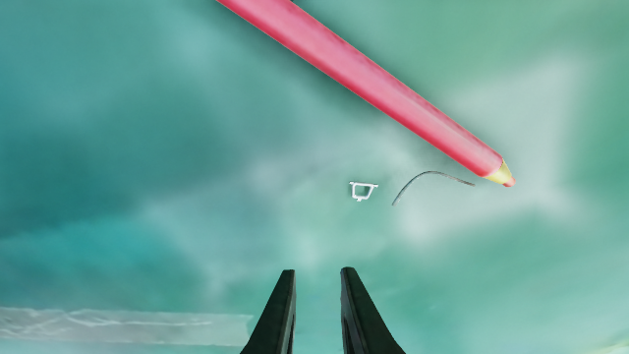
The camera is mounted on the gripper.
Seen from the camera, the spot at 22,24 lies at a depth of 7.4cm.
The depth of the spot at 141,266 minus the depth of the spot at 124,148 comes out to 3.6cm.
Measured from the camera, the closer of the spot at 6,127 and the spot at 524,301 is the spot at 6,127.
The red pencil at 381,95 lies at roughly 7.6cm from the camera.
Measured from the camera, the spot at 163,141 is 9.4cm away.
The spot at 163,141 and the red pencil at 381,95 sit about 8.4cm from each other.
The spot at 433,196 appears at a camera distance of 10.8cm.
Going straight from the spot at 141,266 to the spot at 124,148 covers 7.4cm.
